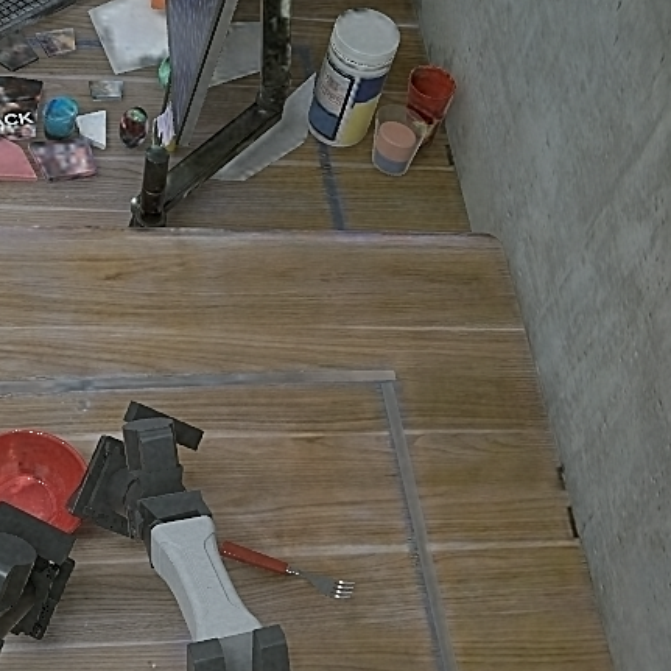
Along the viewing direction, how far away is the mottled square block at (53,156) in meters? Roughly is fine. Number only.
2.1
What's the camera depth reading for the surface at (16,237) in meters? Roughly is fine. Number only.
1.9
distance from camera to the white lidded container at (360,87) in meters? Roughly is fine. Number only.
2.2
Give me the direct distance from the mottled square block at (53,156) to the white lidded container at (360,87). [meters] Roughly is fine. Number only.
0.5
